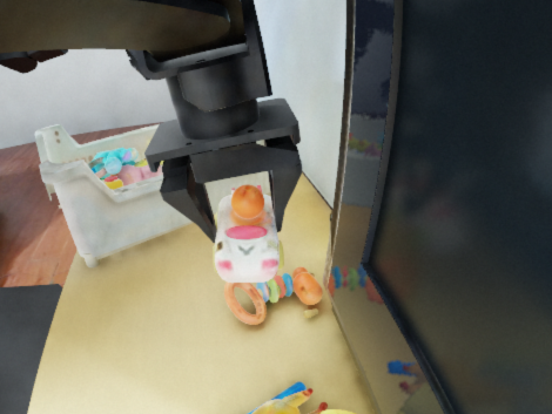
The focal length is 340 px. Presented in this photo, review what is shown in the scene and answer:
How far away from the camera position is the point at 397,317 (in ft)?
0.70

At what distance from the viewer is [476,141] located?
5.43 inches

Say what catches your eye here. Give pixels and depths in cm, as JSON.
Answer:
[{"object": "orange ring rattle", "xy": [283, 285], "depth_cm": 38.1}]

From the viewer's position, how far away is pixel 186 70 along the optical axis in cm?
17.6

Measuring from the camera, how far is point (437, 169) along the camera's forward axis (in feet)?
0.56

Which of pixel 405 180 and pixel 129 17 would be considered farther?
pixel 405 180

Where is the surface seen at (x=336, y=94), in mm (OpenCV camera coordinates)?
(97, -175, 505)

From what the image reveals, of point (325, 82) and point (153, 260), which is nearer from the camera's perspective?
point (153, 260)

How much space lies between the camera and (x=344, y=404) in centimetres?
27.4

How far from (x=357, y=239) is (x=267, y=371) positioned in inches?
6.20

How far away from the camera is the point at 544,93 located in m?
0.09

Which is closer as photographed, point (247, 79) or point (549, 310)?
point (549, 310)

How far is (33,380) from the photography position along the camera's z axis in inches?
18.49

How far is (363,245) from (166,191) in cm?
15.3

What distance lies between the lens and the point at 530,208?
4.32 inches

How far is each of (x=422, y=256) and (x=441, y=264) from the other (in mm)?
19

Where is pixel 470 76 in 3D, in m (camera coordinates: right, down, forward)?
(0.093, -0.060, 0.133)

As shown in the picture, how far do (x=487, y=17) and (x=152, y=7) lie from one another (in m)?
0.14
